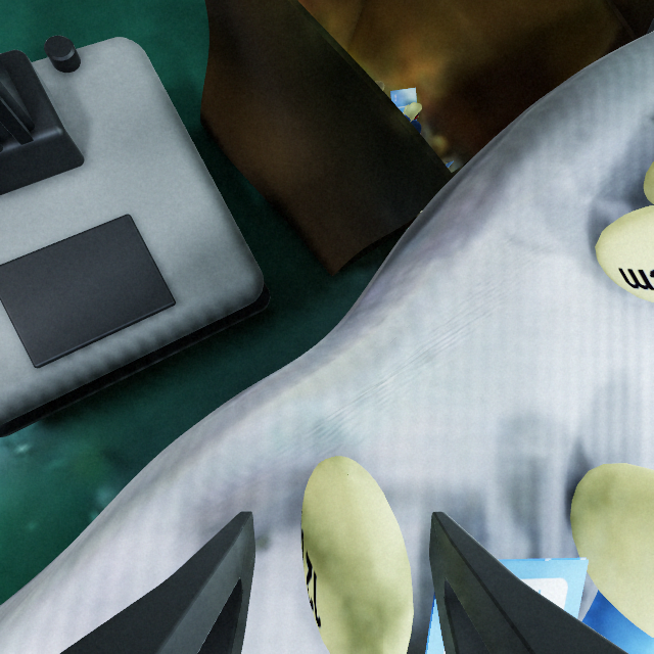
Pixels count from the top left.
How big is the sideways gap from the hand to the surface at (x=642, y=486), and which way, in m? Round it. 0.08 m right.
To get the tool pointing straight at the surface at (x=157, y=547), which way do I go and by how much, in m? Round it. 0.05 m left and 0.01 m down.
Give the straight-line distance between the surface at (x=540, y=519) and the tool tip. I need it in m. Round it. 0.07 m.
Is the surface at (x=642, y=486) still farther away than 0.029 m along the line the tool tip is pointing? No.
